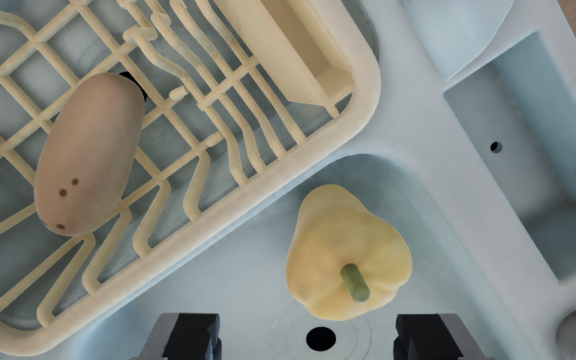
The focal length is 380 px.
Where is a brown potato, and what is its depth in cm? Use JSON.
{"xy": [89, 138], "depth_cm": 15.0}
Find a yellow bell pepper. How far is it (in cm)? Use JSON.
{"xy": [346, 261], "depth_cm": 14.8}
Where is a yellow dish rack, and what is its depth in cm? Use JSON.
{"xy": [321, 74], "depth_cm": 15.9}
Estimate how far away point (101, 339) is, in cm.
18.5
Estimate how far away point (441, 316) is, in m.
0.095
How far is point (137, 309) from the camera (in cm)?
21.8
